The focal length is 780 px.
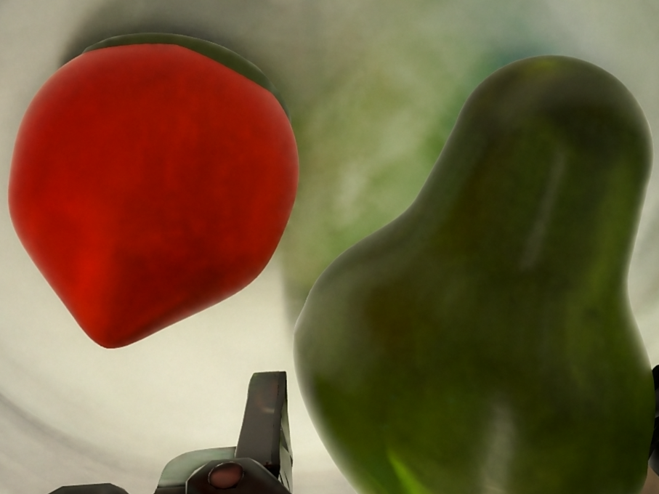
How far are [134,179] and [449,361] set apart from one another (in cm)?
6.1

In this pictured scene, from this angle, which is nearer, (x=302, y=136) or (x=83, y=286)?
(x=83, y=286)

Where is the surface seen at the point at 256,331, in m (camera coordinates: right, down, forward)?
(-0.017, 0.020, 0.182)

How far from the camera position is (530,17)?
0.142m

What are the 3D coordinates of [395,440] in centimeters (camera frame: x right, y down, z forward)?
(1.2, 3.4, 13.6)

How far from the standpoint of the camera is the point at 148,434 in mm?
199

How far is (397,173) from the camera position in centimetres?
16.0

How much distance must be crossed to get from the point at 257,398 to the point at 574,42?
9.0cm

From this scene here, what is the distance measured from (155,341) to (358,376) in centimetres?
5.9

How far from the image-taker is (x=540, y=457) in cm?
12.8

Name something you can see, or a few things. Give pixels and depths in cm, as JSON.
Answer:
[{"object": "red rounded toy", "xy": [174, 213], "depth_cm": 10.6}, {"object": "green pear", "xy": [462, 370], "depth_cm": 13.0}]

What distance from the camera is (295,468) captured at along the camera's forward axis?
0.215m

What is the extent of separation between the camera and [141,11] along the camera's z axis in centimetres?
13.0

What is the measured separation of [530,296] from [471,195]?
0.020 metres

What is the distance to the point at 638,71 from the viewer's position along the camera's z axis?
0.154 metres

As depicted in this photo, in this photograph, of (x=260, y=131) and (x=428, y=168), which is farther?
(x=428, y=168)

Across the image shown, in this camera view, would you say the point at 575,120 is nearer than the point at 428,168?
Yes

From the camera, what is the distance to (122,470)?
19.8 centimetres
